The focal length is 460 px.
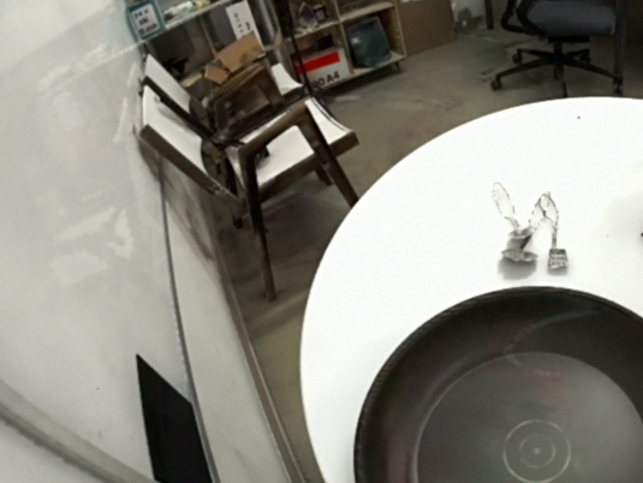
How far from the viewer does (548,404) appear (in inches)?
14.93

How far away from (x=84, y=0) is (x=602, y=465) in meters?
1.589

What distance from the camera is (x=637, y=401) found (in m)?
0.342

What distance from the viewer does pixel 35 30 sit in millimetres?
693

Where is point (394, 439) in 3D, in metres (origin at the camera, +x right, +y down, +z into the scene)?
(0.064, 0.183, 0.395)

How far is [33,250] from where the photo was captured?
1.528 ft

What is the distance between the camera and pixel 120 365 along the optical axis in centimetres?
55.3

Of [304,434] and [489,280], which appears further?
[304,434]

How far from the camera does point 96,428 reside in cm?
41.8

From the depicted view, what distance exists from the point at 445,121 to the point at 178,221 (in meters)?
1.400

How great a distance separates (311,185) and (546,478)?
1833 mm

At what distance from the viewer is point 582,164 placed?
61.2 centimetres

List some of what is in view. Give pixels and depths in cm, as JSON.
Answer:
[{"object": "armchair", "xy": [303, 124], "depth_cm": 130.4}]

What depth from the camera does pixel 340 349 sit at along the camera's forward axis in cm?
51.4

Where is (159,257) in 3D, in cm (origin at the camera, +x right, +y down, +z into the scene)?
(-35.9, 2.9, 97.9)

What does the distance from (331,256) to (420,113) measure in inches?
73.51

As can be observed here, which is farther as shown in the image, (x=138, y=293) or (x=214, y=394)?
(x=214, y=394)

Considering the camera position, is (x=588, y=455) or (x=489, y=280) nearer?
(x=588, y=455)
